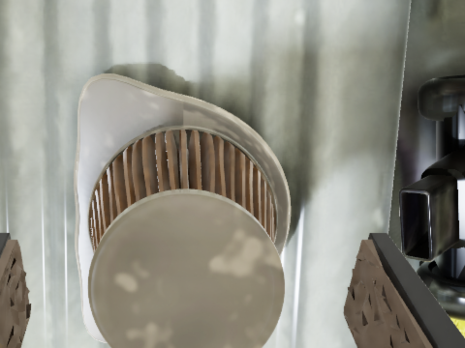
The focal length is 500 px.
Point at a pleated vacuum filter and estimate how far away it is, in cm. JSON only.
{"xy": [171, 262], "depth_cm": 12.1}
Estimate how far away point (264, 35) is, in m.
0.196
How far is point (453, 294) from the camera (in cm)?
27.5
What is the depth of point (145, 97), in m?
0.185
